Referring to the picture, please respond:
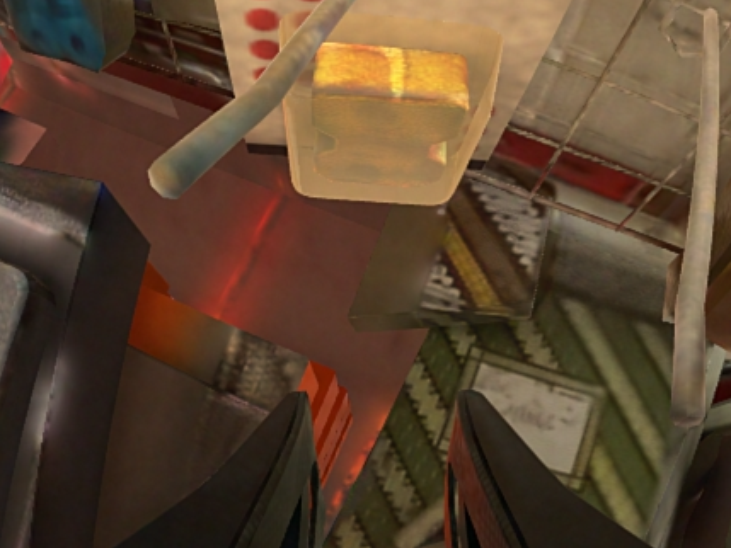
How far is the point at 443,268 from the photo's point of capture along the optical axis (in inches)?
13.96

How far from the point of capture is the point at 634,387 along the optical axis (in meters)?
0.356

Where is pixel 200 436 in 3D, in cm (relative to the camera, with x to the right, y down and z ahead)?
(-4.1, 4.2, 14.0)

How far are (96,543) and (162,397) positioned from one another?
0.044m

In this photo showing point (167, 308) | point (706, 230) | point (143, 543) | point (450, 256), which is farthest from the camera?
point (450, 256)

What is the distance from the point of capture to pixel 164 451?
5.43 inches

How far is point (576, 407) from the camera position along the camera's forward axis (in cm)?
35.3

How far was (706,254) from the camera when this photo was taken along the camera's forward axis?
0.081 m

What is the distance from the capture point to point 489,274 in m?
0.346

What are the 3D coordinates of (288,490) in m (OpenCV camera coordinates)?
(-0.010, 0.028, 0.072)

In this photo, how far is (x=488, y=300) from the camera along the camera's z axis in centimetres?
33.9

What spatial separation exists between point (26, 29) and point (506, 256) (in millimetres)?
292

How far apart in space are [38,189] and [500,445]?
0.112 m

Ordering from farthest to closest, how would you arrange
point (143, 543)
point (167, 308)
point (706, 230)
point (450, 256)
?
point (450, 256), point (167, 308), point (706, 230), point (143, 543)

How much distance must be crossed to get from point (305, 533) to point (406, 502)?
26.4cm

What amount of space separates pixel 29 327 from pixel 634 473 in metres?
0.356

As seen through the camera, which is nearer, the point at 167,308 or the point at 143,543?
the point at 143,543

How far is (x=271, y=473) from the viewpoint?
2.73 inches

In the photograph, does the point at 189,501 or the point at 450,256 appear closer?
the point at 189,501

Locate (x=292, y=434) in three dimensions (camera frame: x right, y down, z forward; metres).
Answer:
(-0.010, 0.023, 0.080)

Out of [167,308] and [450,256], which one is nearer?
[167,308]

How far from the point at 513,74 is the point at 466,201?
213 millimetres

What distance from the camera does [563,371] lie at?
36.0cm
